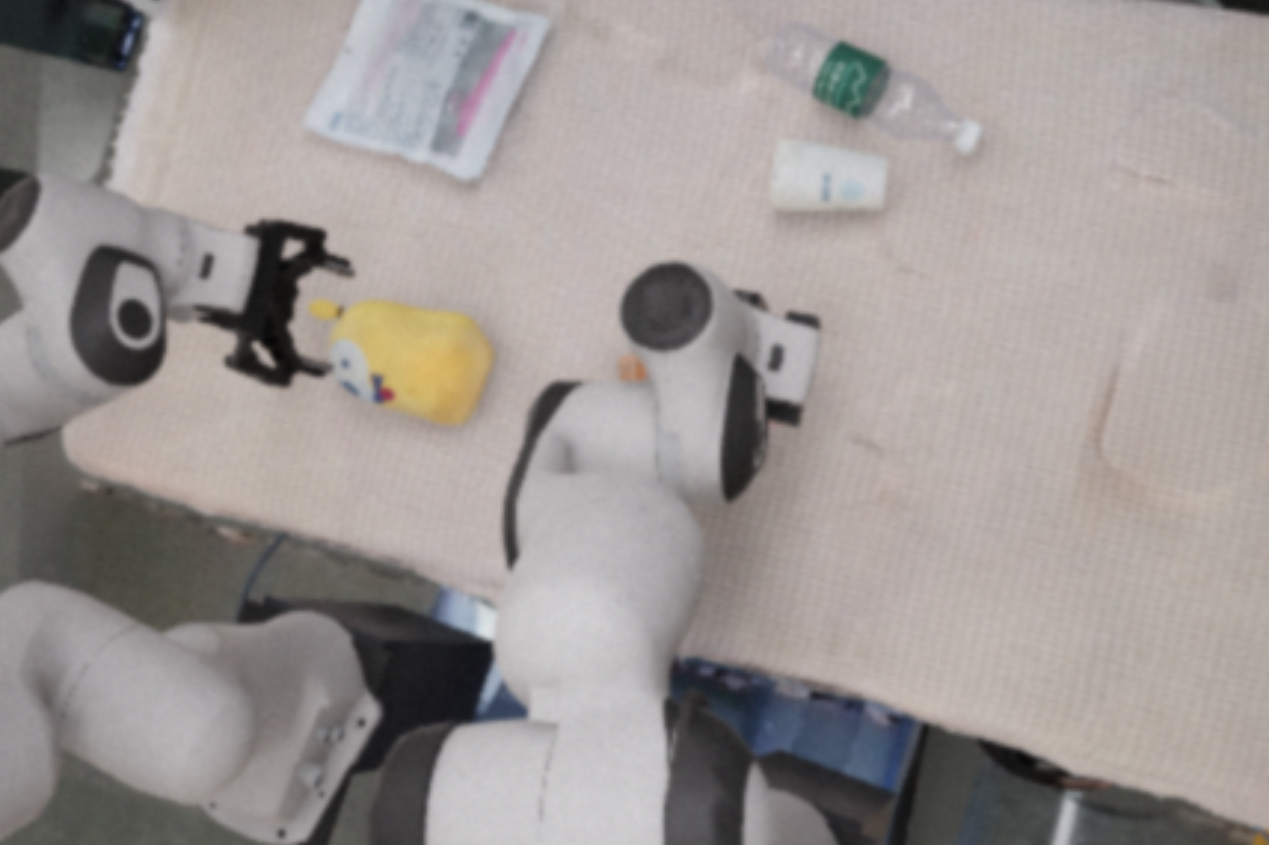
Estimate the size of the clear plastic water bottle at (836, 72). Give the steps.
Physical size: about 20.1 cm
Edge pixels: (771, 41), (957, 131)
Size in pixels = sqrt((957 - 771)^2 + (131 - 41)^2) = 207 px
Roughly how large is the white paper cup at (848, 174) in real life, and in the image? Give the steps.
Physical size: about 8.6 cm
Edge pixels: (795, 174), (885, 174)
Size in pixels = 885 - 795 = 90 px
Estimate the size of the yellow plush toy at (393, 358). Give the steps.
Physical size: about 15.9 cm
Edge pixels: (329, 347), (488, 374)
Size in pixels = sqrt((488 - 329)^2 + (374 - 347)^2) = 161 px
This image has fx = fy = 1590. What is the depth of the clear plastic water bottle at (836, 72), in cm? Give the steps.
Distance from the camera = focal length * physical size / size in pixels = 1590 * 20.1 / 207 = 154.4 cm
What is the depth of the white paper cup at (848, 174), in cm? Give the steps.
Distance from the camera = focal length * physical size / size in pixels = 1590 * 8.6 / 90 = 151.9 cm
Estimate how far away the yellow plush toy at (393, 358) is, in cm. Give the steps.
Distance from the camera = focal length * physical size / size in pixels = 1590 * 15.9 / 161 = 157.0 cm
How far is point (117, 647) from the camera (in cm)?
124.1
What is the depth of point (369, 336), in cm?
155.3
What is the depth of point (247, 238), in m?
1.297
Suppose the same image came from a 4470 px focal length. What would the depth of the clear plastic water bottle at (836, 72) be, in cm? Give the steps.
Distance from the camera = focal length * physical size / size in pixels = 4470 * 20.1 / 207 = 434.0 cm
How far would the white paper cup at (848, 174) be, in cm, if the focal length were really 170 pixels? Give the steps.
Distance from the camera = focal length * physical size / size in pixels = 170 * 8.6 / 90 = 16.2 cm
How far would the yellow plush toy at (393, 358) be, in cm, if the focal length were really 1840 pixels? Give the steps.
Distance from the camera = focal length * physical size / size in pixels = 1840 * 15.9 / 161 = 181.7 cm
